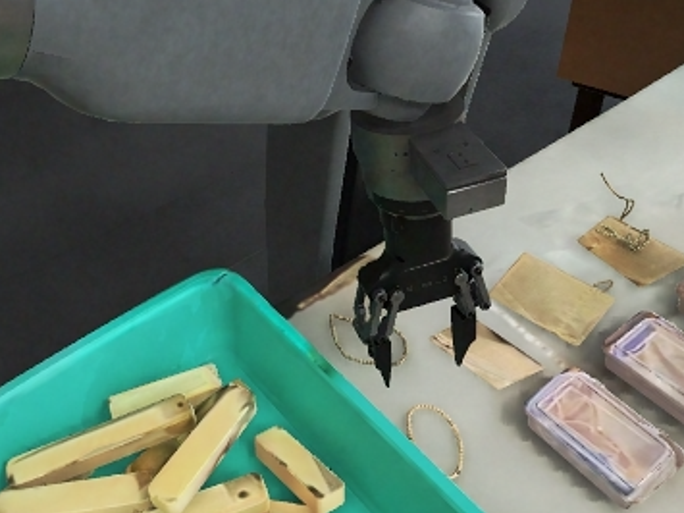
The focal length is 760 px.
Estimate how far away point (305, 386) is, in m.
0.631
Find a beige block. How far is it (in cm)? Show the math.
Position in the image: (166, 498)
Edges: (158, 507), (248, 391)
Apparent span = sqrt((248 - 158)**2 + (507 - 391)**2) = 147 px
Physical span ~ 11.6 cm
Distance from the camera = focal length * physical span / apparent span = 760 * 11.6 / 147 = 60.0 cm
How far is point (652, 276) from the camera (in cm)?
75.7
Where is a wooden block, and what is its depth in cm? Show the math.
Position in the image: (106, 440)
Edges: (8, 481), (193, 409)
Apparent span = sqrt((193 - 8)**2 + (481 - 409)**2) = 199 px
Physical span ~ 16.0 cm
Distance from the camera = focal length * physical span / apparent span = 760 * 16.0 / 199 = 61.1 cm
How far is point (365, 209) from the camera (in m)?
0.857
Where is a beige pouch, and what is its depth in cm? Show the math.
Position in the image: (550, 307)
Edges: (511, 266), (601, 317)
Apparent span = sqrt((601 - 511)**2 + (317 - 266)**2) = 103 px
Physical span ~ 9.8 cm
Distance from the camera = focal length * physical span / apparent span = 760 * 9.8 / 103 = 72.3 cm
